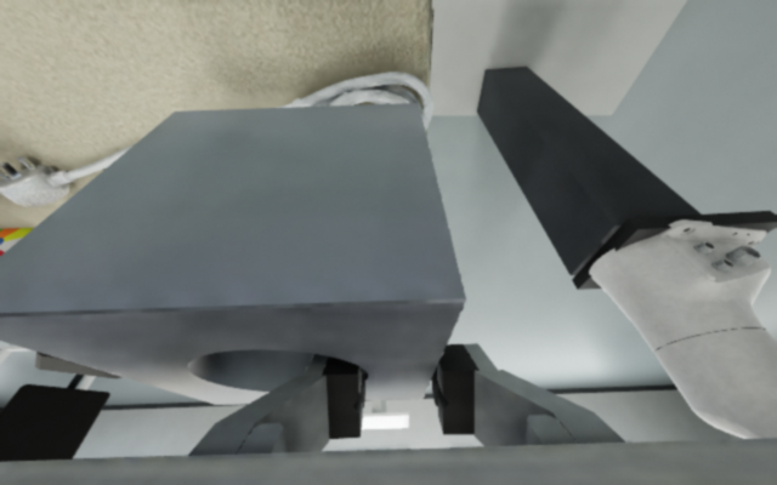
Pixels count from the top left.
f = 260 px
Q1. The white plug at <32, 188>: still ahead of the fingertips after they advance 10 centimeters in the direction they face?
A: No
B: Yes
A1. B: Yes

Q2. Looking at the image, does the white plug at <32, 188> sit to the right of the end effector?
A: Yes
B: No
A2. B: No

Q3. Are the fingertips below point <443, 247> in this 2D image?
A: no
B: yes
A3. B: yes

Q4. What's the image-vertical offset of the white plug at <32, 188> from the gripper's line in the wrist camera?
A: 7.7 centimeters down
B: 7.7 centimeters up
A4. B: 7.7 centimeters up

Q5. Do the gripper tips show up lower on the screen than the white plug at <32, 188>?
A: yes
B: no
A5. A: yes

